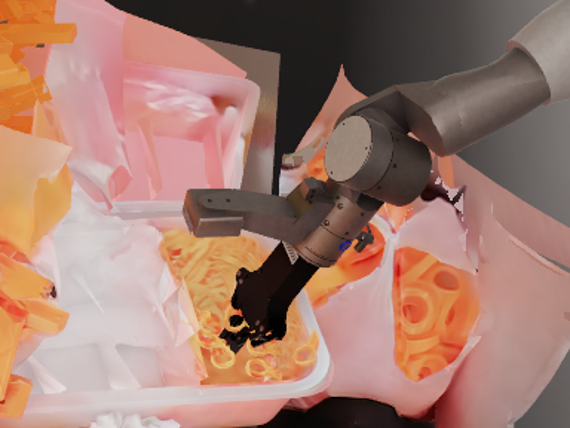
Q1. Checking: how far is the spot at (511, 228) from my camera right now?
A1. Looks like 180cm.

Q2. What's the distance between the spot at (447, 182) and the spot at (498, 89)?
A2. It comes to 53cm.

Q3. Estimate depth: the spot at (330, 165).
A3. Approximately 133cm.

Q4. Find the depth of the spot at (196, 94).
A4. It's roughly 178cm from the lens.

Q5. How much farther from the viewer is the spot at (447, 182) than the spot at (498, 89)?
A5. Looks like 52cm.

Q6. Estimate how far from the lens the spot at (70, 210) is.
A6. Roughly 150cm from the viewpoint.

